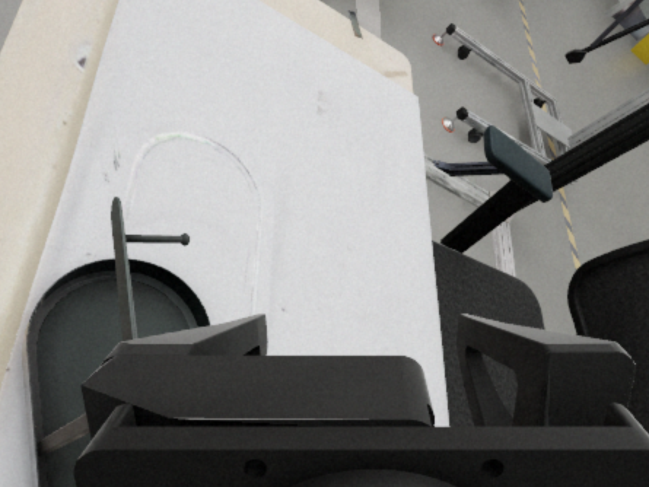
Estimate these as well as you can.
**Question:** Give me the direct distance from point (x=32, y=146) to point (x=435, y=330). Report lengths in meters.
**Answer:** Straight line: 0.535 meters.

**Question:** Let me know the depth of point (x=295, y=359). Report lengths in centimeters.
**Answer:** 10.7 centimeters or so.

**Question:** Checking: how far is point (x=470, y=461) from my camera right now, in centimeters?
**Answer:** Close to 8.1 centimeters.

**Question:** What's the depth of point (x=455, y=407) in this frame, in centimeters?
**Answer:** The depth is 93.8 centimeters.

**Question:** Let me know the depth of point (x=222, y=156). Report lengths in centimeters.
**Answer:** I'd say 62.2 centimeters.

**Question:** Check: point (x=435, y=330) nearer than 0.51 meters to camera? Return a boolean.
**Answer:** false

